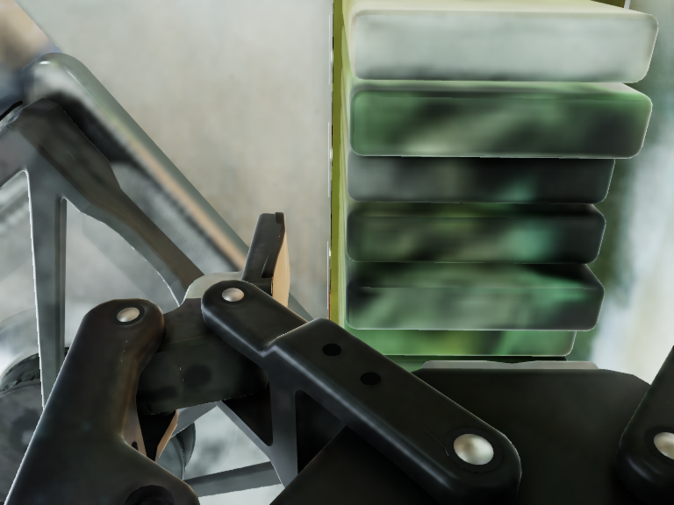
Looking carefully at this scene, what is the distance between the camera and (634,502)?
7.6 centimetres

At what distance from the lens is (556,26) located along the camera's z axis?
0.391 feet

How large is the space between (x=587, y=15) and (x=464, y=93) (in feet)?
0.094

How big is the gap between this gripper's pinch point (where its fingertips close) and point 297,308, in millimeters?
127

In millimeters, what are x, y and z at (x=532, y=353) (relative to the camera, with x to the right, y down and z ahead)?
(53, 27, 161)

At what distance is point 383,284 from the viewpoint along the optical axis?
142 mm

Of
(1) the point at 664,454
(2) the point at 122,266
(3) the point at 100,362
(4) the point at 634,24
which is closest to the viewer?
(1) the point at 664,454

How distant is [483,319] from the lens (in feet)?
0.475

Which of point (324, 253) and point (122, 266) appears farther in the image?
point (122, 266)

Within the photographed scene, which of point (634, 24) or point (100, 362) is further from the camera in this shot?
point (634, 24)

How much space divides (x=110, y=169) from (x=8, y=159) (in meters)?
0.039

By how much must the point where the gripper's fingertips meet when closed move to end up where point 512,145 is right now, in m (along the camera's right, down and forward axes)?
(0.007, -0.015, -0.048)

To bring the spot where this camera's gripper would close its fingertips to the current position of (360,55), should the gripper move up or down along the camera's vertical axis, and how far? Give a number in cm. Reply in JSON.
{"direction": "up", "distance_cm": 3.3}

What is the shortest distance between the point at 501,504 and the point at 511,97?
81mm

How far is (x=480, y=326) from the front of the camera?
14.6cm

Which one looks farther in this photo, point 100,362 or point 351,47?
point 351,47

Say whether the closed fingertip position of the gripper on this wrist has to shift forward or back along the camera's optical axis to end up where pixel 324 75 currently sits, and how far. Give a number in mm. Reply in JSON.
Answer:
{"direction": "forward", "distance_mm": 67}

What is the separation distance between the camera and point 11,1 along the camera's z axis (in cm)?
25.1

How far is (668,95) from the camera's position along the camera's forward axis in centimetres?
13.0

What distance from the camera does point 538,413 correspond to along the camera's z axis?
0.297 feet

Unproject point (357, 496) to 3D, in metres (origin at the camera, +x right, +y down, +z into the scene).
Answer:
(0.003, 0.032, 0.078)

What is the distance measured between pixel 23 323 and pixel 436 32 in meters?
0.295

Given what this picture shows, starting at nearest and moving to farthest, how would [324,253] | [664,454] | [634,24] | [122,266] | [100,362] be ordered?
[664,454] → [100,362] → [634,24] → [324,253] → [122,266]

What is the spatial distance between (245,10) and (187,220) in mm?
88

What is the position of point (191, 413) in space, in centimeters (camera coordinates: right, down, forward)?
(-6.5, 7.2, 26.4)

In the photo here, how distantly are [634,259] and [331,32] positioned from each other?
0.474 feet

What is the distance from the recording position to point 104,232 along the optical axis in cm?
30.3
